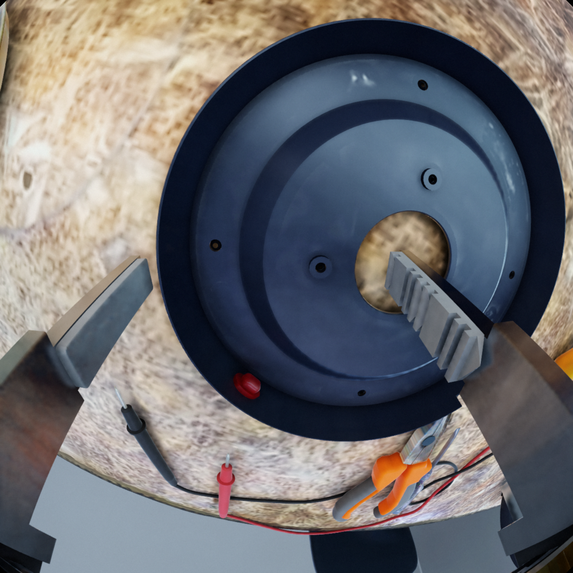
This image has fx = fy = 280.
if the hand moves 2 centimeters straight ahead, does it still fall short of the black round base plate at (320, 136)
Nope
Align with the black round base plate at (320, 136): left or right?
Right
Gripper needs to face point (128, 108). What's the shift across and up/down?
Left: 4.7 centimeters / up: 5.5 centimeters
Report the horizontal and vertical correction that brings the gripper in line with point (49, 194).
Left: 8.9 centimeters / up: 3.0 centimeters
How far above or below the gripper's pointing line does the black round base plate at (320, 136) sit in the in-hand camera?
Up: 3.8 centimeters
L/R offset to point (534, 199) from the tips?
Right: 11.3 centimeters
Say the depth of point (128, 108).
6.9 centimeters
